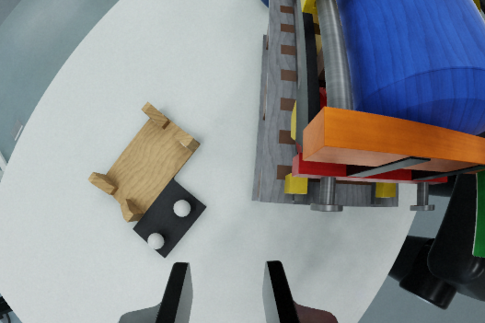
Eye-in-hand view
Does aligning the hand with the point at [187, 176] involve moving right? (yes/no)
No
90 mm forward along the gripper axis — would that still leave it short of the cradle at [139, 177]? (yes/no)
Yes
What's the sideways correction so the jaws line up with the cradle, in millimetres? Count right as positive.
-107
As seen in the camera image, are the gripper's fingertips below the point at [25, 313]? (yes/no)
No
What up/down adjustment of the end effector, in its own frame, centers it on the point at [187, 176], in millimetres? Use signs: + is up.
-16
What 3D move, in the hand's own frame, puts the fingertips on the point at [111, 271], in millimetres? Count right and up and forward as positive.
(-150, -135, 131)
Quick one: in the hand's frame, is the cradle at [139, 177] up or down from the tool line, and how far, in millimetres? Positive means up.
-17
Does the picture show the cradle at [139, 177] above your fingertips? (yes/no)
Yes
